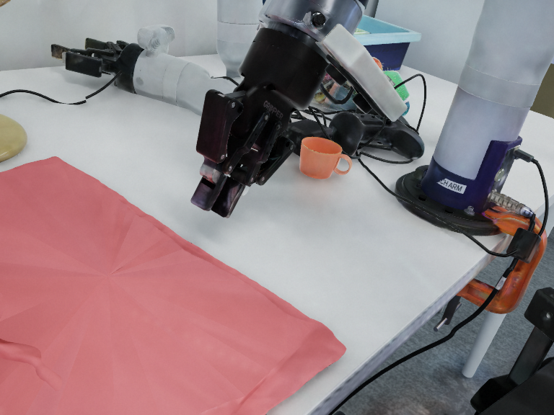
**how far away is the point at <93, 180> from the camera in this shot
A rough figure will do. Use a full sentence.**
The point at <93, 180> lies at roughly 25 inches from the camera.

**Find the distance between the orange cup at <312, 166> and the camera. A rough figure will do. Use a full sentence.**
From the lens, the orange cup at <312, 166> is about 30 inches away.

**is the point at <86, 76> closer than 80 inches to the camera
True or false?**
True

